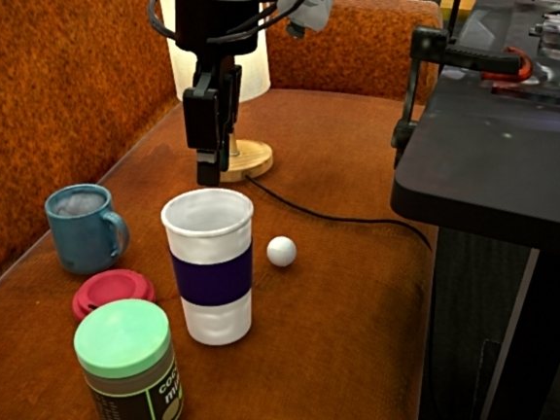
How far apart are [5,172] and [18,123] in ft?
0.257

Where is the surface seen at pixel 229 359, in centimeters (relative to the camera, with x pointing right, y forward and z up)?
(-5.3, 68.1, -15.9)

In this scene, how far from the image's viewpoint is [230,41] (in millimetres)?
545

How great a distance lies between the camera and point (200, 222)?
0.692 meters

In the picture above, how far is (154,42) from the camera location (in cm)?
128.8

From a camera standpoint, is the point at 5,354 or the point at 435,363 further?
the point at 435,363

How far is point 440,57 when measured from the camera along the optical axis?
1.766ft

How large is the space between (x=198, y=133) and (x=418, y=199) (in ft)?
0.718

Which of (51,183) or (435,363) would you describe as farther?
(435,363)

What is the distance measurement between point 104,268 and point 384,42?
76.3cm

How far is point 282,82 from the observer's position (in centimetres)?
136.8

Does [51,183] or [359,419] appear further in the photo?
[51,183]

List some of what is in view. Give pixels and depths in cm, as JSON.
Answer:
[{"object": "blue mug", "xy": [87, 230], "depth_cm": 76.5}]

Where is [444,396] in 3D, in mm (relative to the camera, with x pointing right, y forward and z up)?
(313, 1211, -354)

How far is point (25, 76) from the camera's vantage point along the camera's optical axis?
3.080 feet

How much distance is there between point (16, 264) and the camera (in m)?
0.863

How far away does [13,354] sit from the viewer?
0.699 metres

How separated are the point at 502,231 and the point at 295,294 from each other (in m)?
0.394
